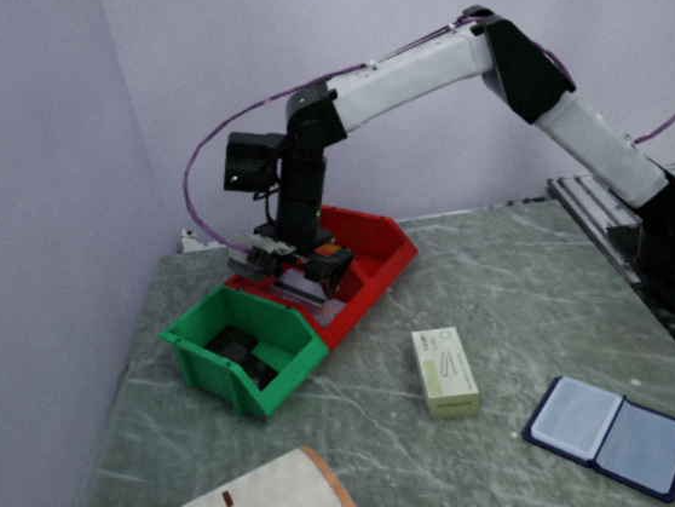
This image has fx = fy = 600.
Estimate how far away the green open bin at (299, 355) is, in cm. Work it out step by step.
True size: about 15.5 cm
Edges: (202, 387), (284, 304)
Size in the image = sqrt((284 - 202)^2 + (387 - 304)^2) = 117 px
Depth = focal length * true size / size in the image = 600 * 15.5 / 117 = 79.5 cm
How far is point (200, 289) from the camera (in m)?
1.018
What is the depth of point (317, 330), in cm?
78.6
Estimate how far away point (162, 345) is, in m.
0.908
